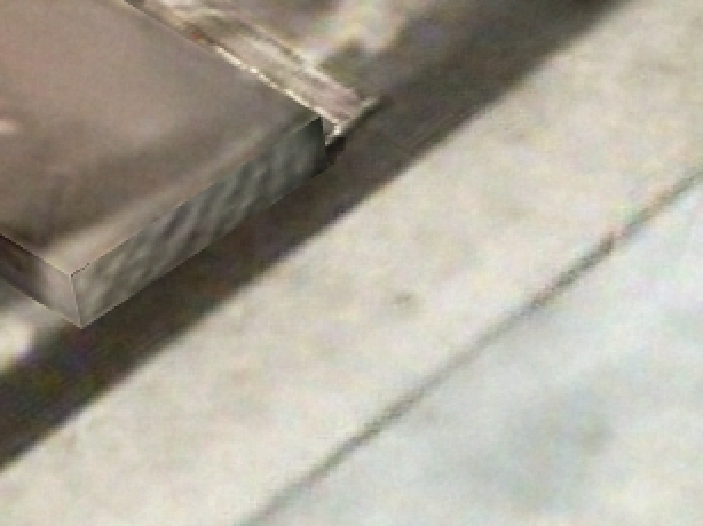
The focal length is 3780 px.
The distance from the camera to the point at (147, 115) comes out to 73.7 cm.
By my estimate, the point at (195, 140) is 73.2 cm from the camera.
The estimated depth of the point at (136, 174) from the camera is 72.5 cm.
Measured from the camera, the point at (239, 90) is 74.2 cm away.
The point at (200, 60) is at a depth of 74.8 cm.
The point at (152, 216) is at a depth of 71.7 cm.
